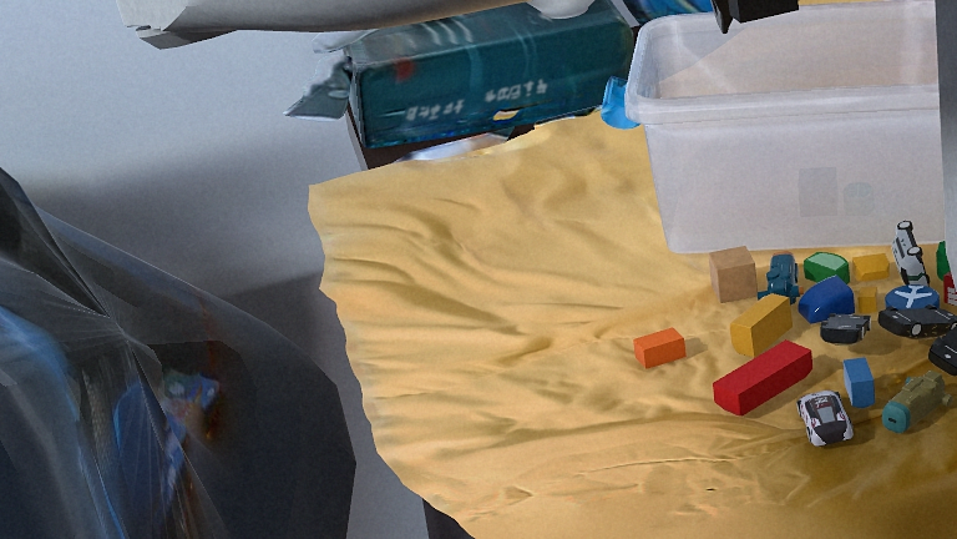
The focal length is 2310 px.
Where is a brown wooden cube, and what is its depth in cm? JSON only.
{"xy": [742, 277], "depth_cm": 175.5}
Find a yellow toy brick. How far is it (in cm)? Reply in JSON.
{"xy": [769, 317], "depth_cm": 169.1}
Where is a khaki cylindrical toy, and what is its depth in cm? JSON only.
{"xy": [917, 398], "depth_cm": 157.1}
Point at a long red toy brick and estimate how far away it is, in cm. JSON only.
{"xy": [771, 364], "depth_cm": 163.2}
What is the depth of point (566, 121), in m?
2.055
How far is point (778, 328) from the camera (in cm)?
170.3
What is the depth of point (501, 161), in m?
1.976
